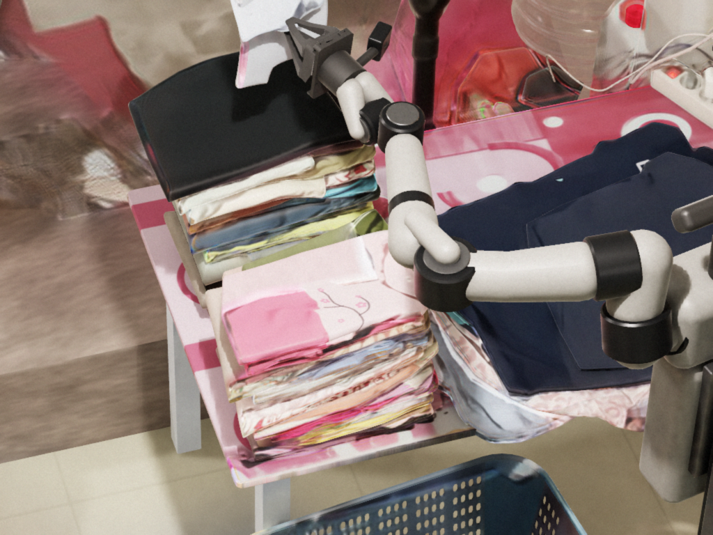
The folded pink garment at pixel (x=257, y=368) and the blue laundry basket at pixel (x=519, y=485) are 1.6 feet apart.
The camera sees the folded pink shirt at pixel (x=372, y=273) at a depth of 14.0 feet.
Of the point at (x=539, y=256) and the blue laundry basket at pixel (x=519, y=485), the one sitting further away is the blue laundry basket at pixel (x=519, y=485).
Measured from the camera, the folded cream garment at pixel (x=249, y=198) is 14.3 feet away.
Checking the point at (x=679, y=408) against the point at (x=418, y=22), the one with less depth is the point at (x=679, y=408).
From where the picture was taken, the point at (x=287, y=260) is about 14.0 feet away.
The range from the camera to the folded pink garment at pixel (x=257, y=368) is 13.7 feet.
